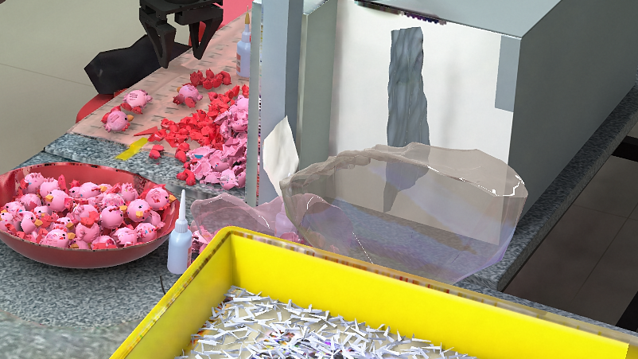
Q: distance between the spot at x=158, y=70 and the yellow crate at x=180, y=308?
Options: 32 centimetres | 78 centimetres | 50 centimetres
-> 78 centimetres
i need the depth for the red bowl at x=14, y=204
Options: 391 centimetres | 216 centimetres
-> 216 centimetres
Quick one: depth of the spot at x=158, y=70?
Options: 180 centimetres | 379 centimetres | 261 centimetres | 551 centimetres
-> 261 centimetres
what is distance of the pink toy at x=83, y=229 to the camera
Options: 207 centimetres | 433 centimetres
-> 207 centimetres
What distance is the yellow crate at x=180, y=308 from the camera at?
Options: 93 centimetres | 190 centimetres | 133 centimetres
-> 190 centimetres
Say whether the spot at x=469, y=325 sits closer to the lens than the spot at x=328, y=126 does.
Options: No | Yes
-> Yes
